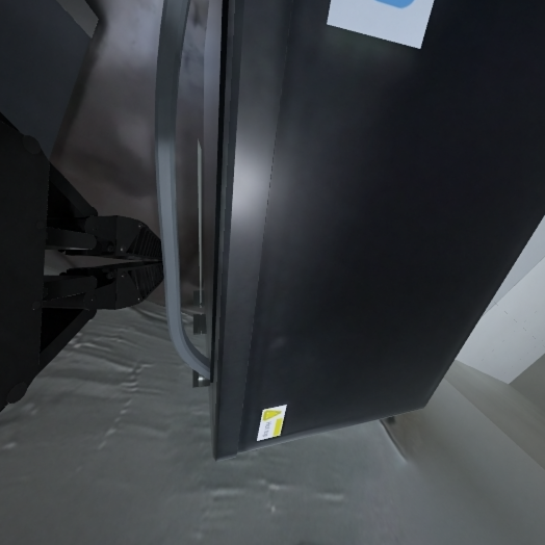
### How much more must the gripper move forward for its fingers to be level with pixel x=484, y=261 (millimetres)?
34 mm.

### With respect to the TCP, which is closer, pixel x=521, y=243 or pixel x=212, y=358?
Pixel x=212, y=358.

### Is it a move to the right to line the TCP up with pixel x=484, y=261? Answer yes or no.
Yes.

